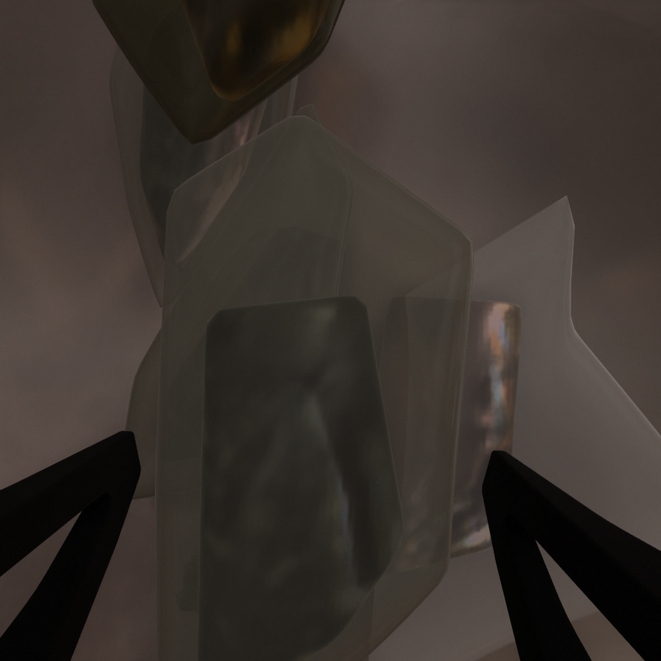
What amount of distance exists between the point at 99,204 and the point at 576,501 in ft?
0.569

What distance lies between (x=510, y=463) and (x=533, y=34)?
0.520ft

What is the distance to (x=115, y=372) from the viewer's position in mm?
159

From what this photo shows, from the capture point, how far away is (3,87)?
0.162 meters

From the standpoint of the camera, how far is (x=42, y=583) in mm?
87

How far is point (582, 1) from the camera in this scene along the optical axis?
0.531ft

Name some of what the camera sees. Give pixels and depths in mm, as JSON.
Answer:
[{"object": "translucent angular container", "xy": [308, 244], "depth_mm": 104}]

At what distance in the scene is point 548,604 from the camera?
0.088m

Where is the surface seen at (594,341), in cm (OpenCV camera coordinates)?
(9.7, 0.4, 15.9)

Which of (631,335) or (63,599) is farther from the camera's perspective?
(631,335)

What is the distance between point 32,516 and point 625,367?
181 mm

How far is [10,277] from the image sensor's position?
0.160 meters

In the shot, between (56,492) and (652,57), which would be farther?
(652,57)

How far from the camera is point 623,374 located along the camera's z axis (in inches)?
6.23

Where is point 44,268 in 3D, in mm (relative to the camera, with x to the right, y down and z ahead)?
(-106, -23, 160)

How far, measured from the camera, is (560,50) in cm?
16.1
